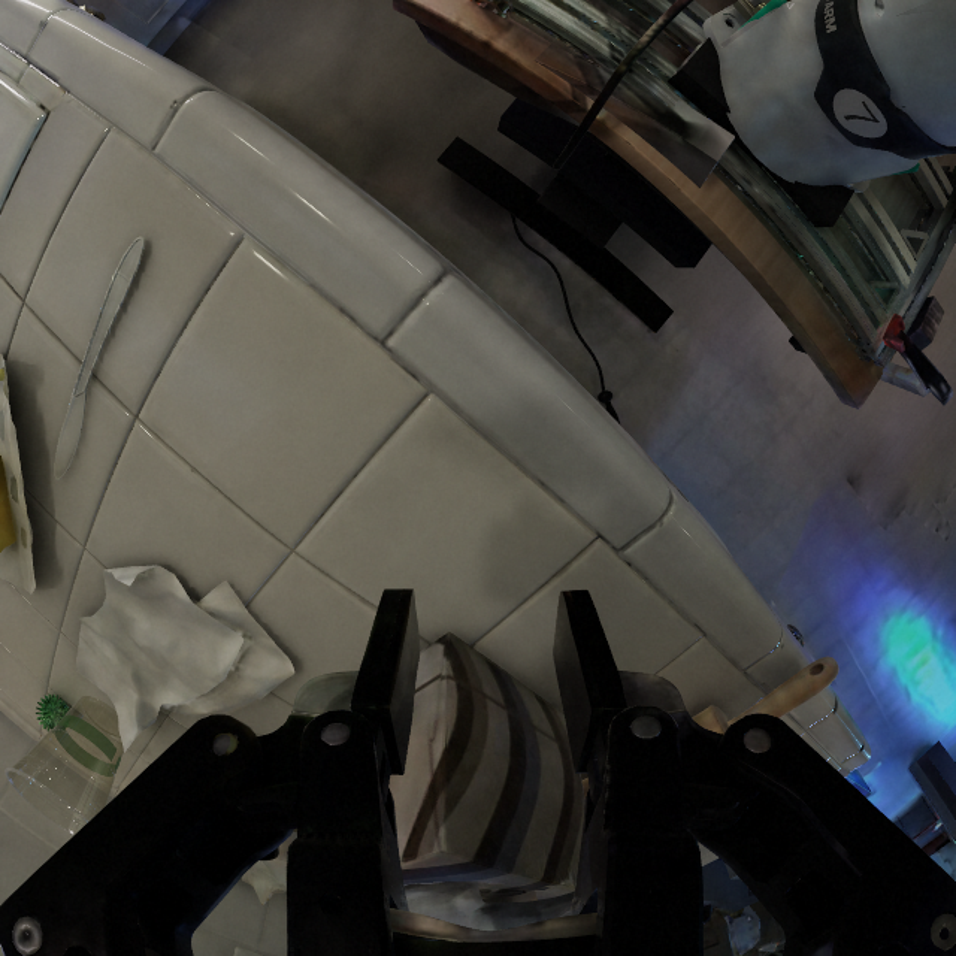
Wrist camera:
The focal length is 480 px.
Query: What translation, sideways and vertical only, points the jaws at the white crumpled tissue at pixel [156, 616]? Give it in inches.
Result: Left by 8.0in; down by 3.9in
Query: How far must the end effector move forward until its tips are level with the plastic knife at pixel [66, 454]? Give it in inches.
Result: About 4.2in
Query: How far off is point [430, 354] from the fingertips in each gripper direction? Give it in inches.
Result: Left by 0.9in; up by 1.8in; forward by 4.5in
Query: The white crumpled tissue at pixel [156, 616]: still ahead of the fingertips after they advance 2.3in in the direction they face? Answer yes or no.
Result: Yes
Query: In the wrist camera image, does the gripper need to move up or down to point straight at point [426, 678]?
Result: Down
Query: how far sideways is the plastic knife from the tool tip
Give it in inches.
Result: Left by 9.5in
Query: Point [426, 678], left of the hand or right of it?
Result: Left
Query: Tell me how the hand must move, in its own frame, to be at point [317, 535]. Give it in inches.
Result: Left by 3.3in; down by 1.7in; forward by 4.4in
